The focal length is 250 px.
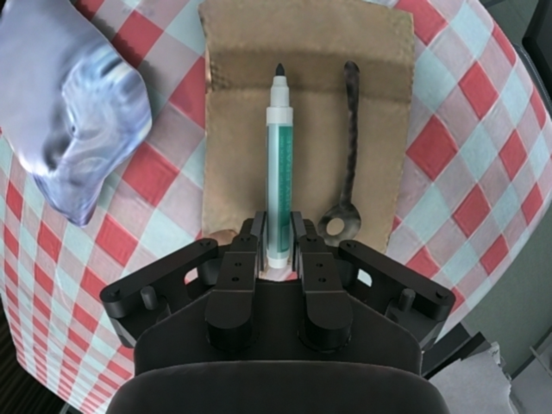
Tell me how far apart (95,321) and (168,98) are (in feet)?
0.946

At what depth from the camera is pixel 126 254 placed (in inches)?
8.05

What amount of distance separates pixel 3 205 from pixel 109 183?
227mm

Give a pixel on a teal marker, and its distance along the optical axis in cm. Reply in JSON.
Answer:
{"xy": [276, 232], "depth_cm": 15.2}

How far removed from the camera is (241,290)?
0.235 ft

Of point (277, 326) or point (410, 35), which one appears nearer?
point (277, 326)

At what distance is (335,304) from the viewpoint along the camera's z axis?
6.2 cm

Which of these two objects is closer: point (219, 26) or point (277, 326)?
point (277, 326)

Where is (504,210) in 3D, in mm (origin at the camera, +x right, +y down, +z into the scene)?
(243, 4, 186)

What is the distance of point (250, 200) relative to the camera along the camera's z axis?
0.174 metres

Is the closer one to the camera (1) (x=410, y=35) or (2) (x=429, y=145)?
(1) (x=410, y=35)

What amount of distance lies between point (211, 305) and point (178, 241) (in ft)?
0.498

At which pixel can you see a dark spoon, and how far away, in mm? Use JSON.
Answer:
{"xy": [349, 220], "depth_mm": 181}

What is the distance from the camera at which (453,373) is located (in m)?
0.237

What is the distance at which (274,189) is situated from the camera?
14.3 centimetres

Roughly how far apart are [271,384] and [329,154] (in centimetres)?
15.9

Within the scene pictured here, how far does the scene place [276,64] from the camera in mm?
143

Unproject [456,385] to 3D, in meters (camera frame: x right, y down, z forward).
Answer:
(0.253, 0.250, 0.220)

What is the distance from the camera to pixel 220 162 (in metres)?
0.168
